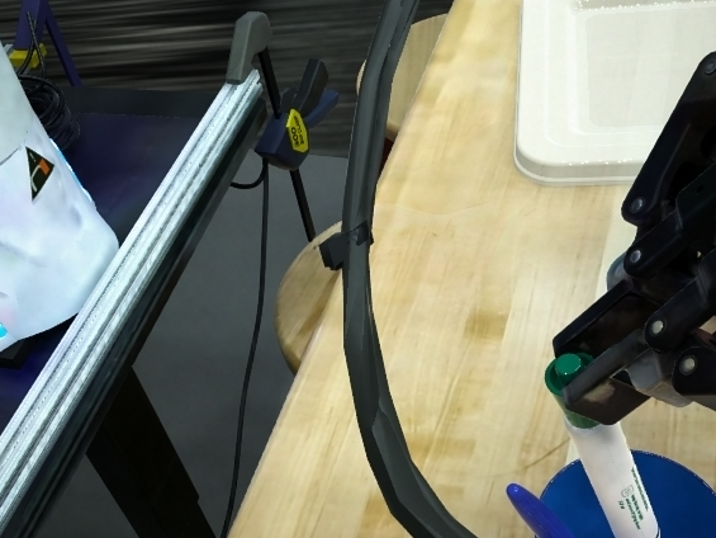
Looking through the camera, the green capped marker @ column 606, row 446 is about 12.7in away.
Between the point at column 626, row 254 and the point at column 112, row 93, the lens is nearest to the point at column 626, row 254.
Relative to the camera, the point at column 407, row 183 sits at a depth of 28.8in.
